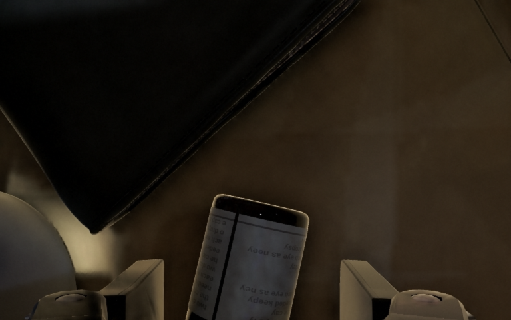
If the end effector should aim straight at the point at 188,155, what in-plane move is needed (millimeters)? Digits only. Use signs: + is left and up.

[18, 38]

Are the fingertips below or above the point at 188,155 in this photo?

below

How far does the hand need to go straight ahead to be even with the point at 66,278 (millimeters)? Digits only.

13

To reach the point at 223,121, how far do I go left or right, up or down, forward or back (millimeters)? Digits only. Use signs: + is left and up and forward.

[8, 47, 11]

